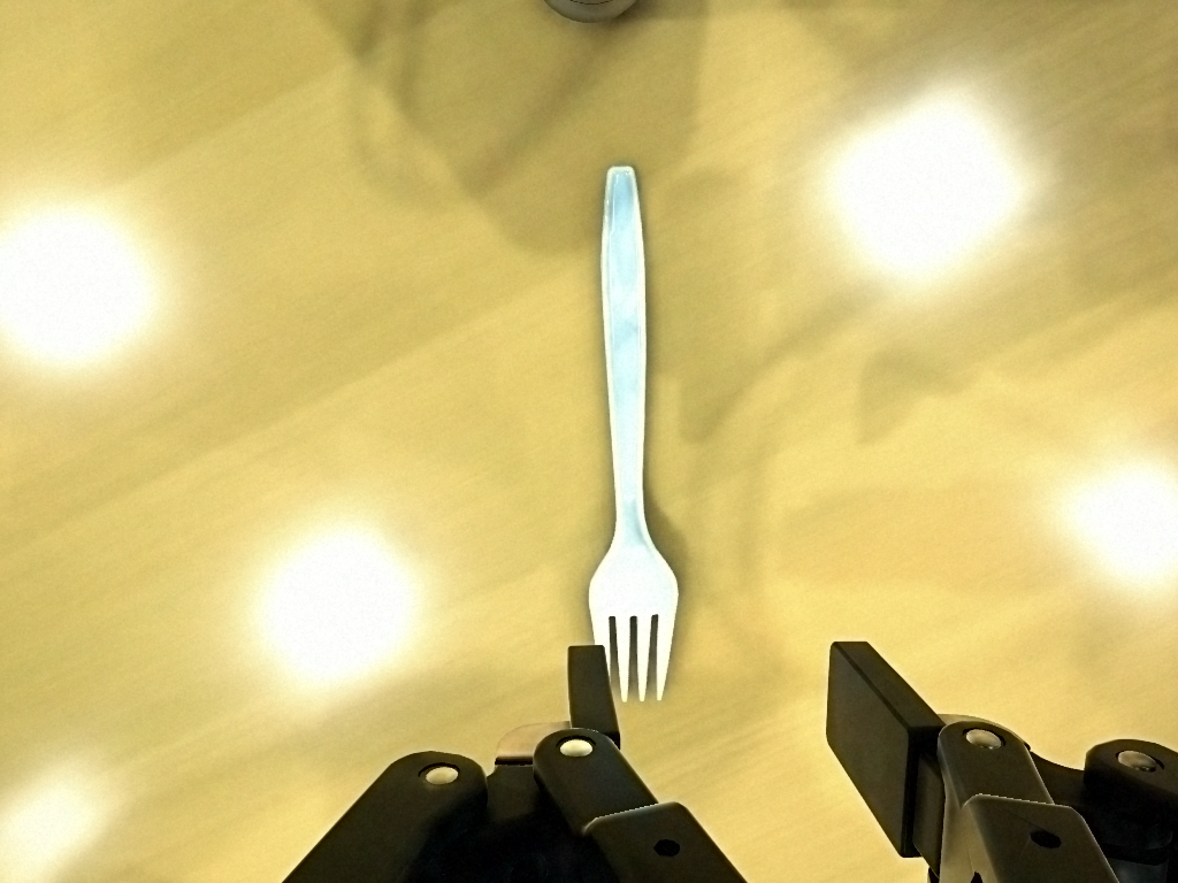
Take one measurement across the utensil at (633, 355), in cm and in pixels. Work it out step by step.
True span ≈ 12.5 cm
Edges: (633, 169), (633, 615)
Span in the image = 615 − 169 = 446 px
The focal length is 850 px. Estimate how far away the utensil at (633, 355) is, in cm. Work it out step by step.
Distance from the camera = focal length × true span / span in the image = 850 × 12.5 / 446 = 23.8 cm
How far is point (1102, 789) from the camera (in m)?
0.115
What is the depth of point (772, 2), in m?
0.228
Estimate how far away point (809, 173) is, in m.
0.237
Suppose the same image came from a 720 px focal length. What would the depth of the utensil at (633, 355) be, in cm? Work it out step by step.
Distance from the camera = focal length × true span / span in the image = 720 × 12.5 / 446 = 20.2 cm
